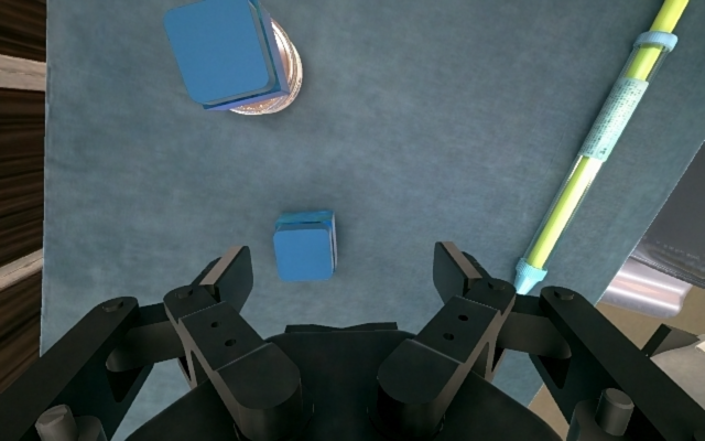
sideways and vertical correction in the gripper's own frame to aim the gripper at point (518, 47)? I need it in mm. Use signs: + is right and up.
(179, 130)
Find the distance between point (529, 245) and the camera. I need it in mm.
391
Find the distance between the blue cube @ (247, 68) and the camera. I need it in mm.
216
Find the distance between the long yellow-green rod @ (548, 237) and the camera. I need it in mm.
360
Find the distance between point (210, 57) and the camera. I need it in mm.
214
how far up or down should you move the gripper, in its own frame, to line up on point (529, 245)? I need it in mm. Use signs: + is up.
-88
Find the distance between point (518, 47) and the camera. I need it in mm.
323
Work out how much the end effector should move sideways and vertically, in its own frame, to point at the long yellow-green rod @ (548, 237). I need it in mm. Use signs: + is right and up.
(231, -67)
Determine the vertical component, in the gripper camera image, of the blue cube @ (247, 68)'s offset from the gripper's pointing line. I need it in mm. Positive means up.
95
